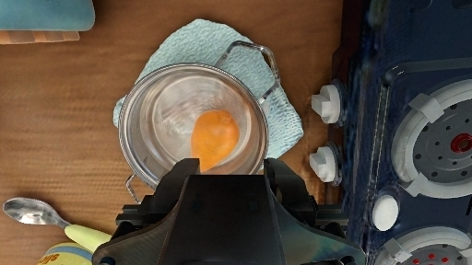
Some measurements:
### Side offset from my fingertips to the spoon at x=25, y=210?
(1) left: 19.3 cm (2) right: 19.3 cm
1

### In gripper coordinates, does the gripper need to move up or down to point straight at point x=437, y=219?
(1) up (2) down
2

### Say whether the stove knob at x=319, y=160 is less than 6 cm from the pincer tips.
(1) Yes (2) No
2

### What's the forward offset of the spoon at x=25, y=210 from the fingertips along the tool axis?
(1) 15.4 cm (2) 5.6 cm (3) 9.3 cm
2

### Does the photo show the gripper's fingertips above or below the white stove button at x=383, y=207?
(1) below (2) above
2

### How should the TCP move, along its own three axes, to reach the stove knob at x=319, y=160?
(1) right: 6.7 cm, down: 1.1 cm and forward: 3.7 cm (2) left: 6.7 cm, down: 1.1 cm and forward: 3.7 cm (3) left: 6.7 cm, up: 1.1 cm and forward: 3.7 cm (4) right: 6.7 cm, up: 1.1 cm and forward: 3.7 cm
1

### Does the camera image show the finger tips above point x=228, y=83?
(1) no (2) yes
1

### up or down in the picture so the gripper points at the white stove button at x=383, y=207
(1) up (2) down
2

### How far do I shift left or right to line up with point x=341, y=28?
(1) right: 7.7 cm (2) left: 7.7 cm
1

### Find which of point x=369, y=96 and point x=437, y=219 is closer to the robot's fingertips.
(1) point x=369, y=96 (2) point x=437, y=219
1

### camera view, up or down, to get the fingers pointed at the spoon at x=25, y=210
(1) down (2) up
1

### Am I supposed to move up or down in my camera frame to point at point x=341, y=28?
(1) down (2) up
2

